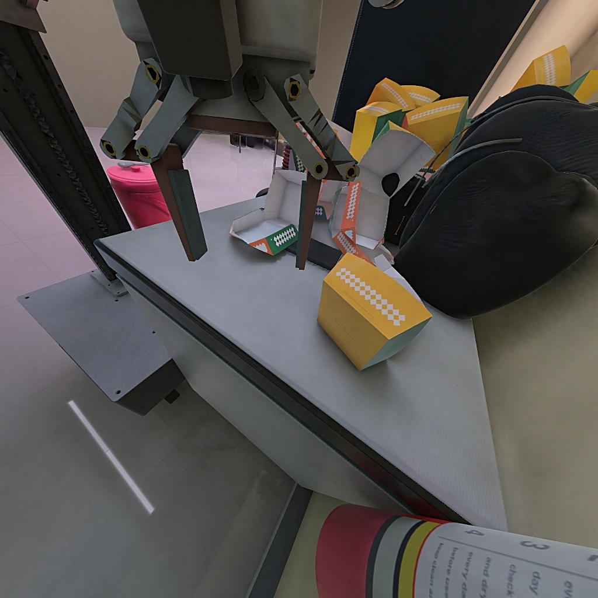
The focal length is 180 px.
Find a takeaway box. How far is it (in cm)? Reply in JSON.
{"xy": [366, 226], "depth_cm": 40.5}
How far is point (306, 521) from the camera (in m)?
0.625
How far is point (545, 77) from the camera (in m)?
0.403
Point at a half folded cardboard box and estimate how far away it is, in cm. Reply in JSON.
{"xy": [392, 309], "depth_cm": 16.8}
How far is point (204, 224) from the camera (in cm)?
37.2
